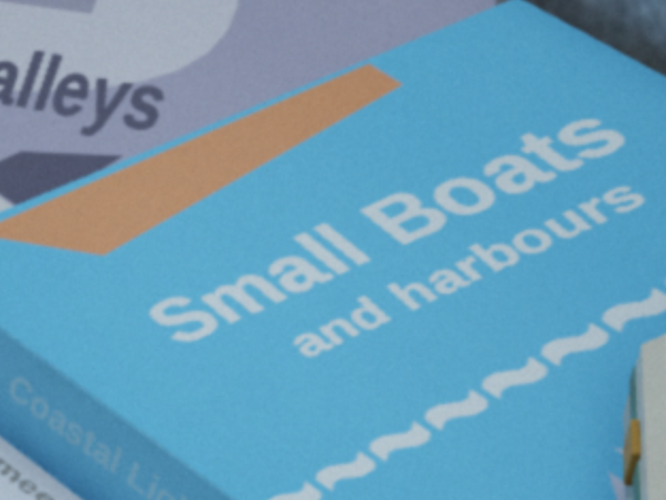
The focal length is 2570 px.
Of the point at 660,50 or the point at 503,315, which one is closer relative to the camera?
the point at 503,315

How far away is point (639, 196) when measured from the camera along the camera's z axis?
538 millimetres

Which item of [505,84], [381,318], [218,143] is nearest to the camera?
[381,318]

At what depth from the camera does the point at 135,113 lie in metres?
0.54

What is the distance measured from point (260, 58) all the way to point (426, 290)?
91mm

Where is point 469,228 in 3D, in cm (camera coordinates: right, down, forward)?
(2.7, -0.4, 51.9)

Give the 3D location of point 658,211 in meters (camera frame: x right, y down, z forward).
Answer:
(0.067, -0.008, 0.534)

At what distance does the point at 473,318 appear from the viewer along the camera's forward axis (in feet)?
1.62

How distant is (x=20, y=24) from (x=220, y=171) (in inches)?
2.76

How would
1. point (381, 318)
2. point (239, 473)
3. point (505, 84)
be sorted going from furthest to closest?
point (505, 84), point (381, 318), point (239, 473)

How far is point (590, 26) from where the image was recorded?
1.981ft

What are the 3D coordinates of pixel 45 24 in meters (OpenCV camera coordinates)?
(-0.063, -0.050, 0.566)

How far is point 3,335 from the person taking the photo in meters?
0.47

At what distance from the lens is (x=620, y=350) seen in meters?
0.49

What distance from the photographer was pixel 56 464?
1.546 feet

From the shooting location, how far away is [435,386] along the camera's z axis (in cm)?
47.3

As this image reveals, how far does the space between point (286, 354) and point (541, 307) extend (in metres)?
0.06

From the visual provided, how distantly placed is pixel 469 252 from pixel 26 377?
0.10 meters

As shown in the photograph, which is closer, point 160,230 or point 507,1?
point 160,230

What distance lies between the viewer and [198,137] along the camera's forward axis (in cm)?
53.3

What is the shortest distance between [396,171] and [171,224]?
5.4 cm

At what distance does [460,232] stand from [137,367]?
0.08 metres
